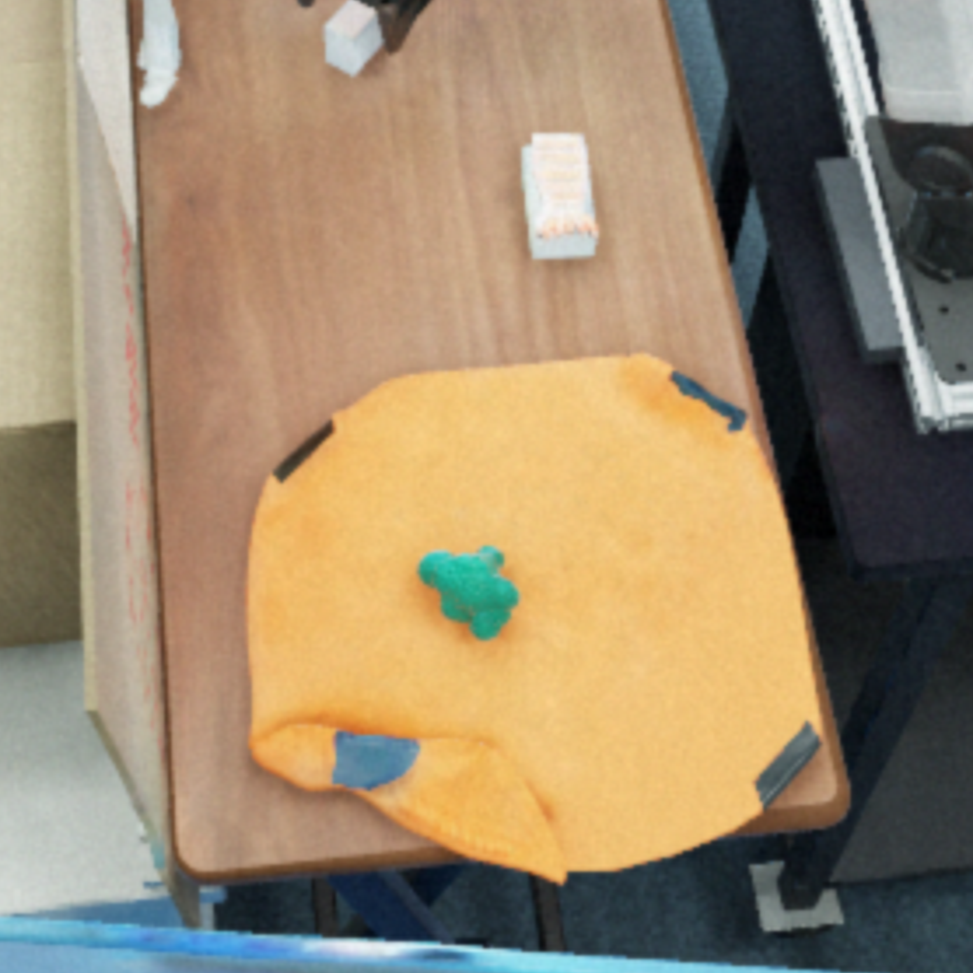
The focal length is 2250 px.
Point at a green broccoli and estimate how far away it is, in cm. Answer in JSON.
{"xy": [484, 589], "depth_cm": 114.5}
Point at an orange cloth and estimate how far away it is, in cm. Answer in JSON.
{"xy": [593, 677], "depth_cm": 115.8}
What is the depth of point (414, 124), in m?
1.372
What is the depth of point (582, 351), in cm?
127.9
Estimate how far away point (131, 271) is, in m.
1.281
